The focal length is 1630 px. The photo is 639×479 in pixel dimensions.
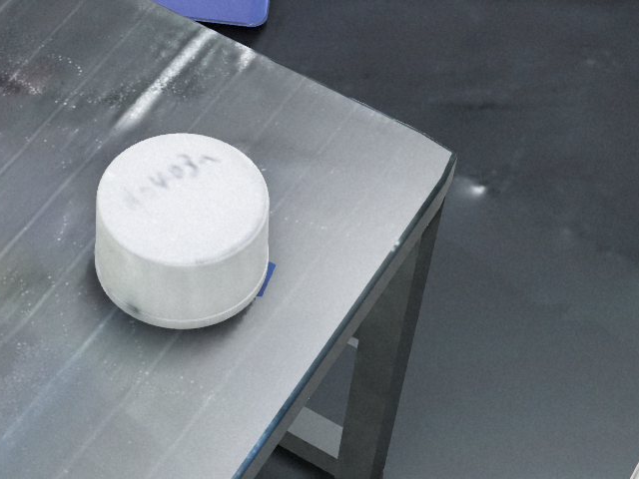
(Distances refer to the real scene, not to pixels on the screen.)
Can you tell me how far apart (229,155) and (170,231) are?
26 millimetres

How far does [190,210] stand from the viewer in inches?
14.28

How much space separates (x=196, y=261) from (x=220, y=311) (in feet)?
0.066

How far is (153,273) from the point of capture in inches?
14.05

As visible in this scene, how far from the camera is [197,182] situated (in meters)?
0.368

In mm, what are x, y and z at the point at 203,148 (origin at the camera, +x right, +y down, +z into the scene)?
(-27, -21, 374)

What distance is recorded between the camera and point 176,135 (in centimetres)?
37.6

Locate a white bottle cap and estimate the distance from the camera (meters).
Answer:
[204, 212], 0.363 meters

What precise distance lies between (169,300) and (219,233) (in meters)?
0.019

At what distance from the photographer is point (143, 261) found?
1.165ft

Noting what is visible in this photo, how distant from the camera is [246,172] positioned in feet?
1.216

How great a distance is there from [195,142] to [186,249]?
0.031 m

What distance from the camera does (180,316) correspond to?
36.8cm

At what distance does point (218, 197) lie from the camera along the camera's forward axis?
1.200ft

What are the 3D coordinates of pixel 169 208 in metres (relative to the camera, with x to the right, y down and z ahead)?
(-0.034, -0.007, 0.363)
